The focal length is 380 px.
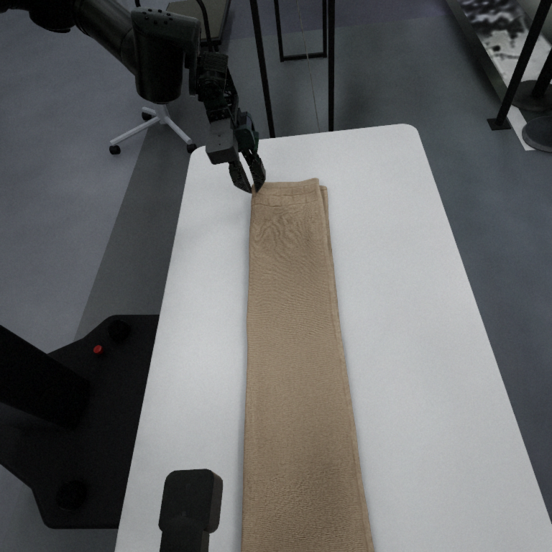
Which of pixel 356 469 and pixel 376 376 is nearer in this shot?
pixel 356 469

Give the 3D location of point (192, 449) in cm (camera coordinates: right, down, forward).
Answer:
(-13.1, 27.2, 60.0)

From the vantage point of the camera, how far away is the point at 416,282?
2.352 ft

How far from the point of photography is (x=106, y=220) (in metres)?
2.065

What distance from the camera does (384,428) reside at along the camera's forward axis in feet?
1.911

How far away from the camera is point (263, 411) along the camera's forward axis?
0.606m

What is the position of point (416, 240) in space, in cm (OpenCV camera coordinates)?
(28.3, -7.2, 77.1)

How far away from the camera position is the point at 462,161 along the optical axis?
6.578 ft

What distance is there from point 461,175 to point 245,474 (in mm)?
1890

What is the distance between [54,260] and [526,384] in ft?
7.001

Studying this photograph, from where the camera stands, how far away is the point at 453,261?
732 millimetres

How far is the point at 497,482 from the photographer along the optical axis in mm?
525

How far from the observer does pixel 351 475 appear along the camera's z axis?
0.544 meters

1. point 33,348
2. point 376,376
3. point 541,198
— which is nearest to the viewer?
point 376,376

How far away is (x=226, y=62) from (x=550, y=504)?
4.802 ft

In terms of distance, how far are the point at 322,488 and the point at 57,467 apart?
2.864 feet

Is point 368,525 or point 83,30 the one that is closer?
point 368,525
